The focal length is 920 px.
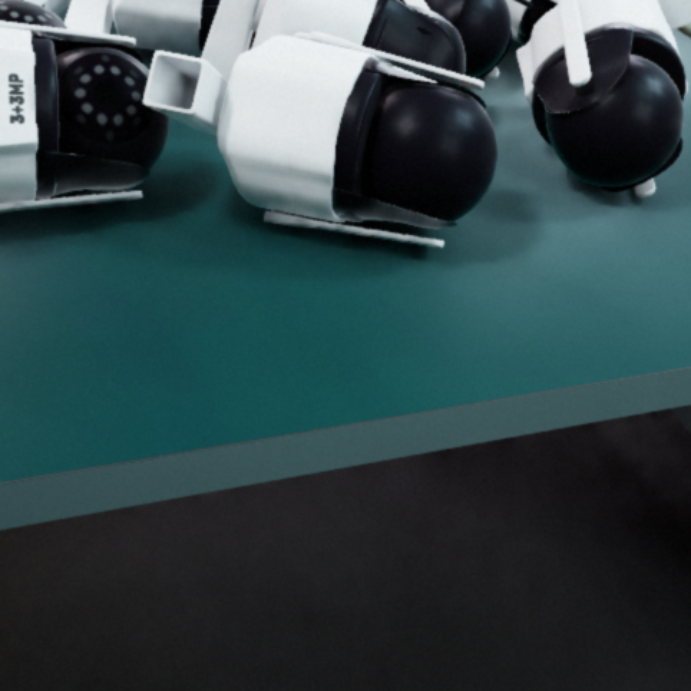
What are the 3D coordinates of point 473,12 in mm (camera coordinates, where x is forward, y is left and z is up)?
(774, -110, 285)

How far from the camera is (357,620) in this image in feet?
4.228

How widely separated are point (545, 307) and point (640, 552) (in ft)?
3.182

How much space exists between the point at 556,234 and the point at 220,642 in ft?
2.694

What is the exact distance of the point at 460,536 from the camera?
4.655 ft

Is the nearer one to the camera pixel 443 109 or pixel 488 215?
pixel 443 109

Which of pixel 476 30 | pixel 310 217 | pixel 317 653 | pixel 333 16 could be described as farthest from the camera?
pixel 317 653

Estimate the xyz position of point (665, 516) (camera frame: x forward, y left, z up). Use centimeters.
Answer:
(148.7, -50.0, -26.5)

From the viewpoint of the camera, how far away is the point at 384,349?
0.525m

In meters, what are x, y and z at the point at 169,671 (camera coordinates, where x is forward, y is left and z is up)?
(1.203, 0.224, -0.413)

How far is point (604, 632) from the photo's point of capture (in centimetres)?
130.9

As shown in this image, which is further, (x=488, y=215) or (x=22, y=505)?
(x=488, y=215)

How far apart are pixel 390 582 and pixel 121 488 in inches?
37.28

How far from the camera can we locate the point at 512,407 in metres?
0.506

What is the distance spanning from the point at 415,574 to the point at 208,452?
0.959 metres

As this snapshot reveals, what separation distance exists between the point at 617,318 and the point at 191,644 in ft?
2.836

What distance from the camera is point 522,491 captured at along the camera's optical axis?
1.504 metres

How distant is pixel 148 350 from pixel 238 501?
95.9 cm

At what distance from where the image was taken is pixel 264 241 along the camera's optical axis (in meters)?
0.605

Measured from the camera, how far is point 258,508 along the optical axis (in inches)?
56.21

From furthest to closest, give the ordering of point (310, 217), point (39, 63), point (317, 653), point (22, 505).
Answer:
point (317, 653)
point (310, 217)
point (39, 63)
point (22, 505)

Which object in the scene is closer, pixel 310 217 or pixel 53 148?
pixel 53 148

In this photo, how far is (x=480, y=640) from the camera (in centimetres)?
128.2
